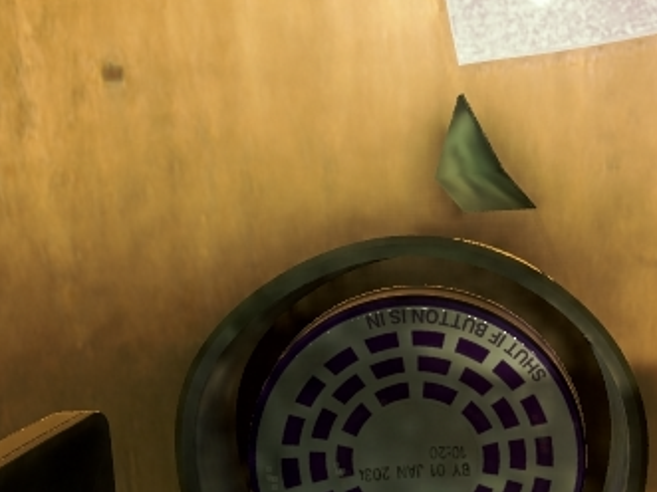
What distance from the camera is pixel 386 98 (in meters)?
0.141

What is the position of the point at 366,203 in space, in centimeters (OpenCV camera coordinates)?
(0.8, -0.8, 14.4)

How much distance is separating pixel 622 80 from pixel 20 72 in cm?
11.4

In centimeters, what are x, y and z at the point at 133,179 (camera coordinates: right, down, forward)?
(-3.6, -1.2, 15.3)

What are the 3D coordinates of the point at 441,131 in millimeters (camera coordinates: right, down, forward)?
(22, -22, 139)

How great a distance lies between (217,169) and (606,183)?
7.5 centimetres

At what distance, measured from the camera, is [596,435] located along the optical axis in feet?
0.455

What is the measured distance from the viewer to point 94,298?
0.157 m

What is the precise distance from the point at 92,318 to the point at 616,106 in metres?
0.111

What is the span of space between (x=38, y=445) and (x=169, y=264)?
0.189 ft

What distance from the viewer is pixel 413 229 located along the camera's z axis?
142mm

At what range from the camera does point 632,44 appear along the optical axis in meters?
0.130

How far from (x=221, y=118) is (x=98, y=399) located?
6.2 centimetres

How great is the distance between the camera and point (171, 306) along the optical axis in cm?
15.4

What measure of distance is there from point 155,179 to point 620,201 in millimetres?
90

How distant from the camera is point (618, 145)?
0.133 meters

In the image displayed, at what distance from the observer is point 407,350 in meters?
0.136

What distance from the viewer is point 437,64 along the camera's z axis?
5.44 inches
